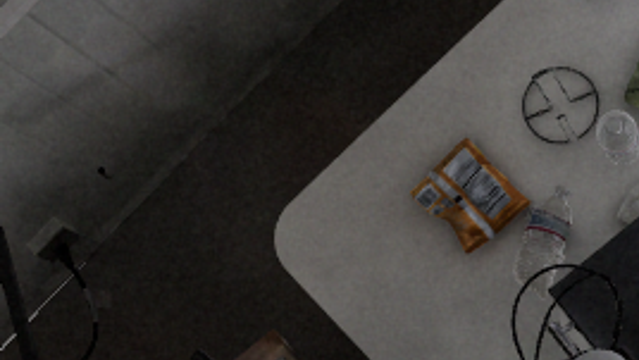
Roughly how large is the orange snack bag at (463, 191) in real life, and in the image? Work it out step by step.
Physical size ≈ 14.5 cm
Edges: (436, 164), (500, 228)
Size in pixels = √((500 - 436)² + (228 - 164)²) = 91 px
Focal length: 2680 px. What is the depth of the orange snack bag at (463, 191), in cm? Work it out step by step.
Distance = focal length · physical size / size in pixels = 2680 · 14.5 / 91 = 427.0 cm
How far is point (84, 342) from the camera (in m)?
5.123
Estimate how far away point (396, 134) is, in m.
4.358
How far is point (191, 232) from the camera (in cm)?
513.1
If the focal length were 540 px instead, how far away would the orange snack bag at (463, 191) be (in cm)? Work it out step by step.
Distance = focal length · physical size / size in pixels = 540 · 14.5 / 91 = 86.0 cm
